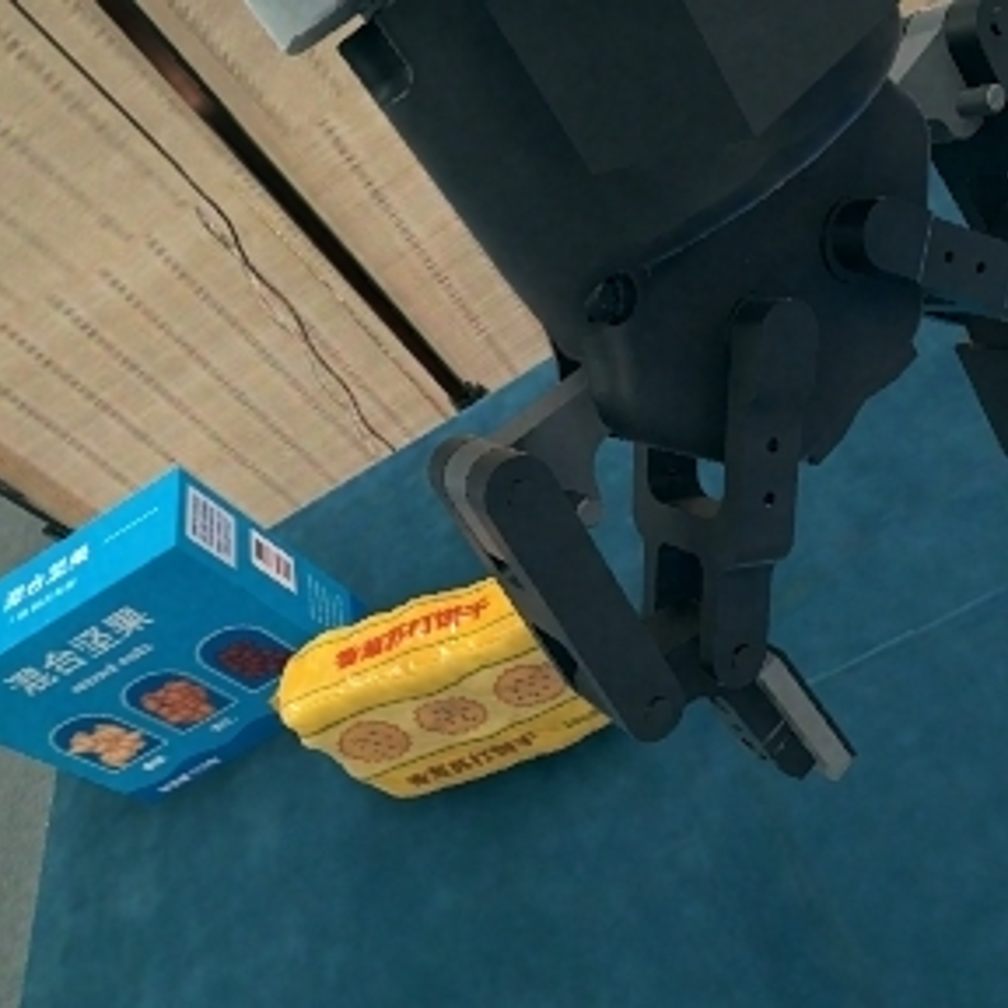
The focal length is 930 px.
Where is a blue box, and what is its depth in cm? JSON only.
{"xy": [162, 593], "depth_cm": 41.3}
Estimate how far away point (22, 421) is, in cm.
100.4
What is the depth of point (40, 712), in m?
0.445
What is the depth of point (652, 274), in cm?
14.4
